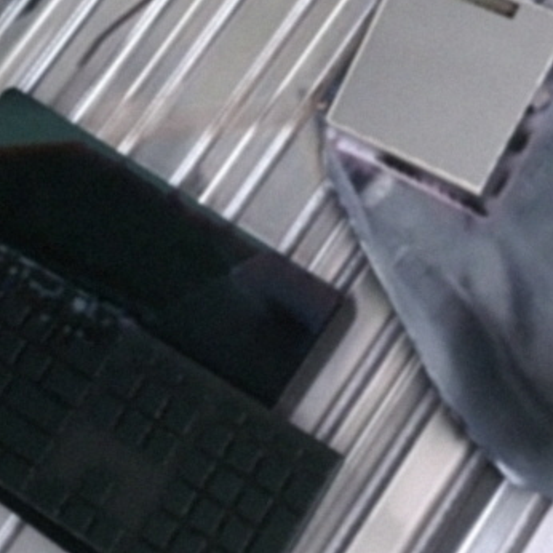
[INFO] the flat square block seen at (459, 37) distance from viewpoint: 70.8 centimeters
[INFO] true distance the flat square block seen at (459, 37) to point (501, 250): 13.3 centimeters
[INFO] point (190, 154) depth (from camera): 73.1 centimeters
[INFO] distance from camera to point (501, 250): 68.3 centimeters
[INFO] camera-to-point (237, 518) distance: 66.2 centimeters
